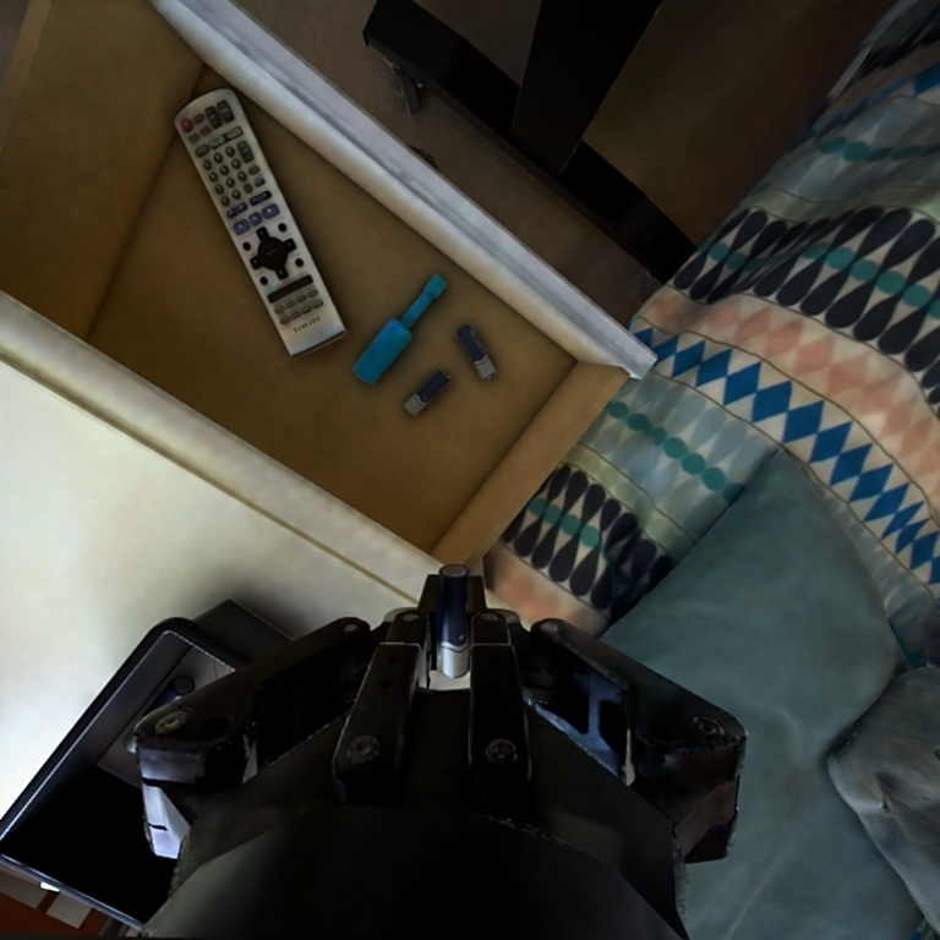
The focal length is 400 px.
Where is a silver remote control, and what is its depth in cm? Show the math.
Position in the image: (220, 131)
Opposite edges: (231, 235), (288, 207)
Apparent span = √((288 − 231)² + (235 − 207)²) = 64 px
Physical span ≈ 5.0 cm
Depth = focal length × physical span ÷ apparent span = 400 × 5.0 ÷ 64 = 31.2 cm
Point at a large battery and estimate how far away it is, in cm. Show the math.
Position in the image: (466, 333)
Opposite edges: (461, 326), (490, 378)
Apparent span = √((490 − 461)² + (378 − 326)²) = 60 px
Physical span ≈ 5.0 cm
Depth = focal length × physical span ÷ apparent span = 400 × 5.0 ÷ 60 = 33.3 cm
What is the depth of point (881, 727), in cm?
28.8
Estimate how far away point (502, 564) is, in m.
0.363
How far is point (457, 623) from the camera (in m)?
0.172
